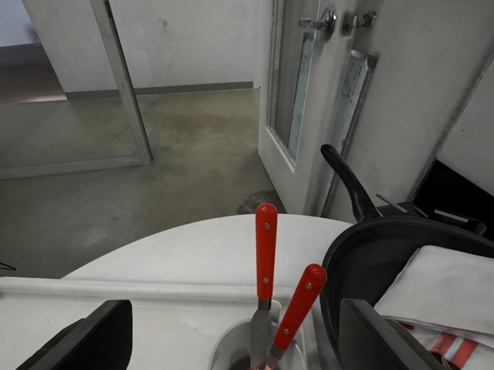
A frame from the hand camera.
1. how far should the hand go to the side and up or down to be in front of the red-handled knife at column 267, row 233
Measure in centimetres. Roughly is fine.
Right: 2cm, up: 0cm
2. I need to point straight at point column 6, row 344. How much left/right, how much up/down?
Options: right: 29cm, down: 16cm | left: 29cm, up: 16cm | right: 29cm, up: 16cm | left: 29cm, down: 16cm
left: 29cm, down: 16cm
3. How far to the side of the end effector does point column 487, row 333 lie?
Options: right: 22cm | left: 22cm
right: 22cm
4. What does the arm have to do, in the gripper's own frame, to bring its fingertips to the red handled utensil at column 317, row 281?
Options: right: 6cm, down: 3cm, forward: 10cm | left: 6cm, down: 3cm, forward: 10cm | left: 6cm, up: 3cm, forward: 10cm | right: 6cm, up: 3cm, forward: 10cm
right: 6cm, down: 3cm, forward: 10cm
